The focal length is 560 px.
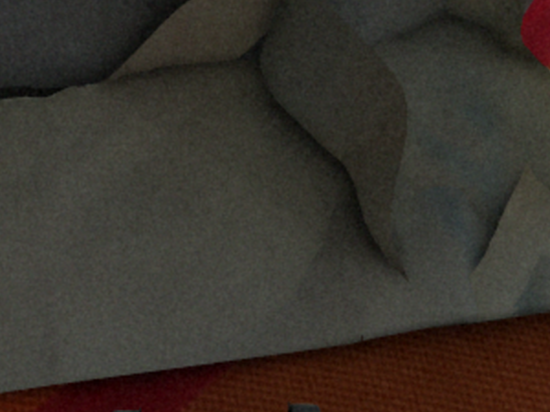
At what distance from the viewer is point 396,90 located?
0.32m

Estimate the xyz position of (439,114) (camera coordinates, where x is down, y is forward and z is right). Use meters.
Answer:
(-0.066, 0.435, 0.116)

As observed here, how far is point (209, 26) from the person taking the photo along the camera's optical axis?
36.3cm

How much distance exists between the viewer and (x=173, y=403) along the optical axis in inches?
13.15

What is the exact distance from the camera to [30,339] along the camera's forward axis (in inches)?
12.65

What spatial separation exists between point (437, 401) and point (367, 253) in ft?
0.34

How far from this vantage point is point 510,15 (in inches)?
16.74

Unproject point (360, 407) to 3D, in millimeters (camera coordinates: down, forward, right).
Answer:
(128, 359, 52)

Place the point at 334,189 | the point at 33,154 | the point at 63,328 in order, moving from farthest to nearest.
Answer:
the point at 334,189
the point at 33,154
the point at 63,328

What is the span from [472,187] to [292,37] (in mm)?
170

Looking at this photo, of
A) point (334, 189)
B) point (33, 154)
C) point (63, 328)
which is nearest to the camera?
point (63, 328)

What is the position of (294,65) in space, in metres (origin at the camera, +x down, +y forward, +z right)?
(-0.088, 0.362, 0.010)

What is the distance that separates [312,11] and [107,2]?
0.408ft

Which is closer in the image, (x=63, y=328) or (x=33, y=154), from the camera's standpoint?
(x=63, y=328)

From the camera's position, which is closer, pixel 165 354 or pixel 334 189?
pixel 165 354

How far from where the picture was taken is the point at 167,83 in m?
0.39

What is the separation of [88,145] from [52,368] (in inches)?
5.85

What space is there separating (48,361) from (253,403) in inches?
5.10

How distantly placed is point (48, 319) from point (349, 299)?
0.19m

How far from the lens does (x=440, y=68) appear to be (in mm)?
439

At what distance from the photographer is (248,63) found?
41.5cm

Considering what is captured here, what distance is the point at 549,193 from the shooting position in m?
0.43
